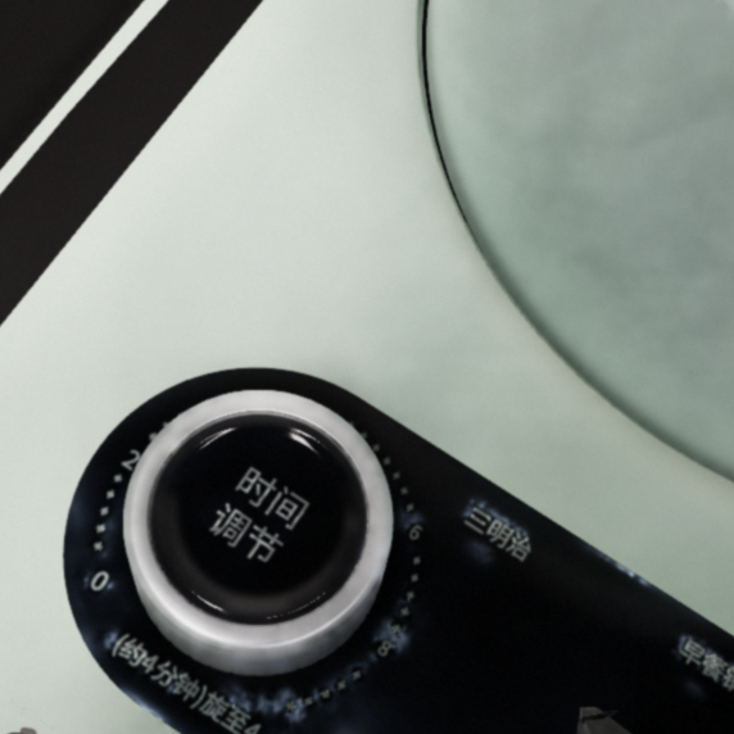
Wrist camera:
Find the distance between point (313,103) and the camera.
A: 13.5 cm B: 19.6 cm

B

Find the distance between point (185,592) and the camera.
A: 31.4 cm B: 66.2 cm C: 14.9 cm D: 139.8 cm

C

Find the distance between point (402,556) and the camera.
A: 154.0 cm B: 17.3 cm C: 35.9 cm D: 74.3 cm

B

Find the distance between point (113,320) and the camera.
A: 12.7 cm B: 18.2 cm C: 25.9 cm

B

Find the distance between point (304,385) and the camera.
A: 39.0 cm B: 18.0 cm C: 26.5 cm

B

